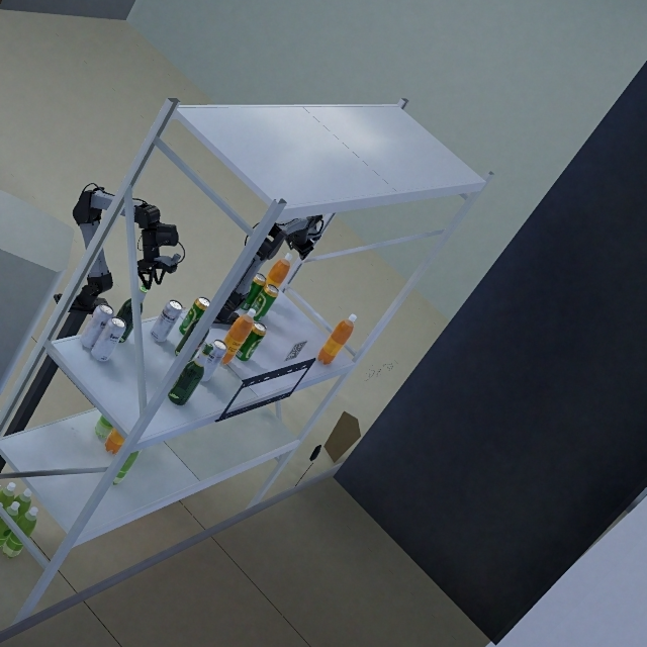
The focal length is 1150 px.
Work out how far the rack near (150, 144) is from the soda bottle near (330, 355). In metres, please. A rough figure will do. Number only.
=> 1.5
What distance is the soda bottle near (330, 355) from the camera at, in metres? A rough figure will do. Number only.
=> 4.7
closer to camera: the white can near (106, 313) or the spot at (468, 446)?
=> white can near (106, 313)
